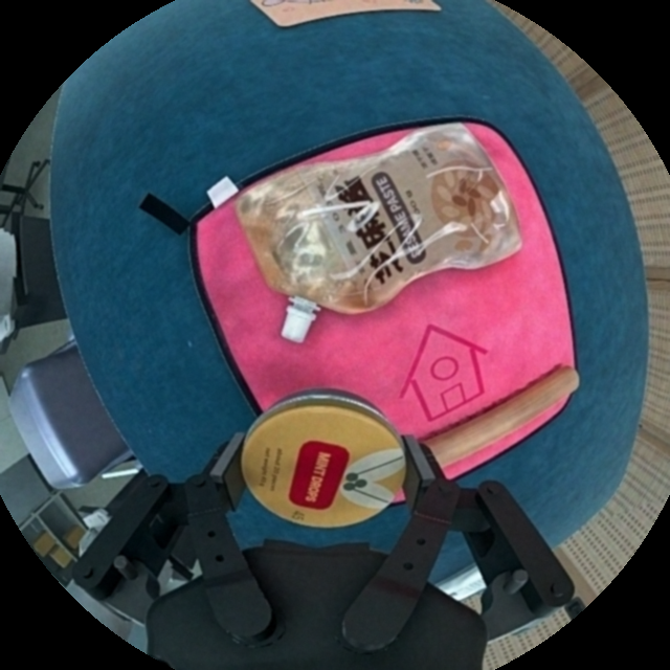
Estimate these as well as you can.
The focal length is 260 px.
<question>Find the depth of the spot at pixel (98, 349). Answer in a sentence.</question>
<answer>That's 6.9 inches.</answer>
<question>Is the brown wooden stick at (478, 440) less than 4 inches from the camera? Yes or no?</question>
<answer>No.</answer>
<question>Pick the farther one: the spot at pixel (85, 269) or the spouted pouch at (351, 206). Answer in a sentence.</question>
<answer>The spot at pixel (85, 269) is more distant.</answer>
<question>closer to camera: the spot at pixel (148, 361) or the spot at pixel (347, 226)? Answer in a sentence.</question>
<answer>The nearer one is the spot at pixel (347, 226).</answer>
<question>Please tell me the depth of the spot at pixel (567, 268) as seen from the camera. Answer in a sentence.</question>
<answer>I'd estimate 6.3 inches.</answer>
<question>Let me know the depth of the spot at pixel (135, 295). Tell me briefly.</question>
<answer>Depth: 6.5 inches.</answer>
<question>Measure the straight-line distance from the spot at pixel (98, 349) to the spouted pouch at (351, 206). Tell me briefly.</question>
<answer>Somewhere around 10.2 inches.</answer>
